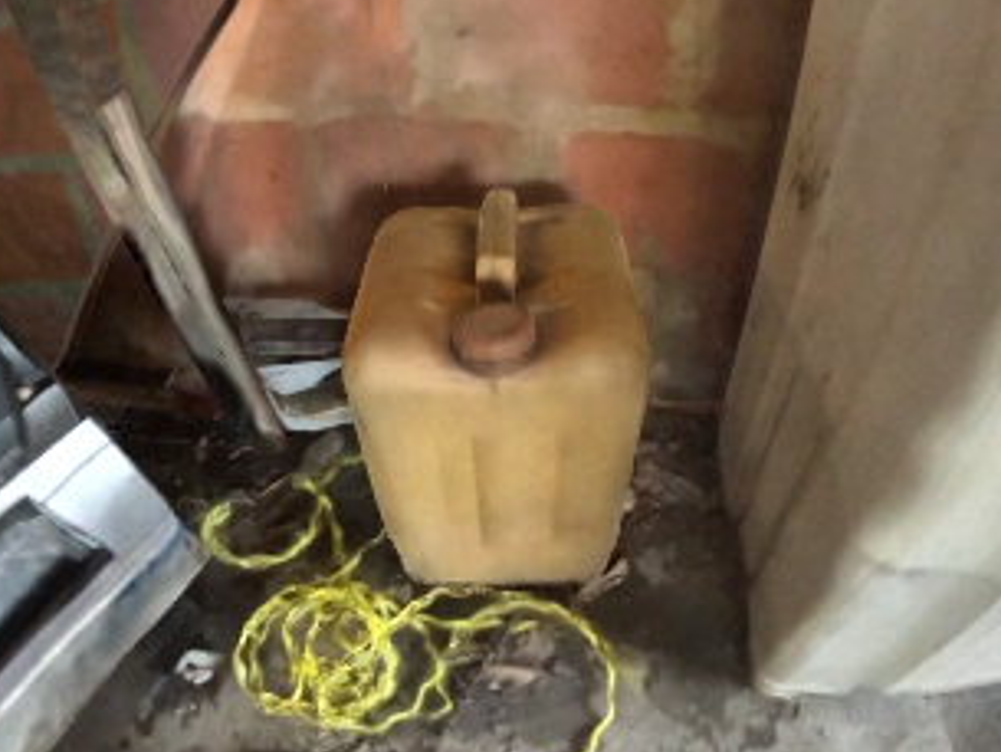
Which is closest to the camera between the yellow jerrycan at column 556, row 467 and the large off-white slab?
large off-white slab

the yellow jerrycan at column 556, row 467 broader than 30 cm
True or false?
False.

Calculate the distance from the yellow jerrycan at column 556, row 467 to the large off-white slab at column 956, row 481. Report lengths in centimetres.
31.6

